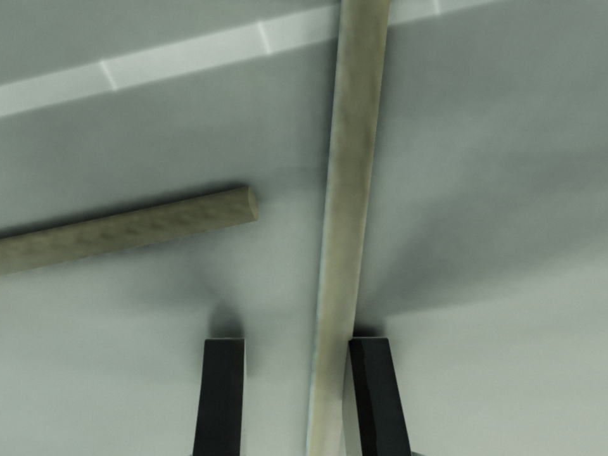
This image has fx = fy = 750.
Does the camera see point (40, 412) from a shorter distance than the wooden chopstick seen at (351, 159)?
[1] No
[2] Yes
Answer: [1] No
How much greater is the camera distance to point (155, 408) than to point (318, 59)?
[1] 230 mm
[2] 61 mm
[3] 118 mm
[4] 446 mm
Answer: [2] 61 mm
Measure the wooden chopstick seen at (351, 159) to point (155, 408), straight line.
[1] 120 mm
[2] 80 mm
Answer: [2] 80 mm
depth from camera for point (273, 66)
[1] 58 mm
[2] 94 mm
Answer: [2] 94 mm
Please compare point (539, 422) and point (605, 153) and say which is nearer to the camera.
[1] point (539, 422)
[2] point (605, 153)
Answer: [2] point (605, 153)
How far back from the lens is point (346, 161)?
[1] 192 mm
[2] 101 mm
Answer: [2] 101 mm
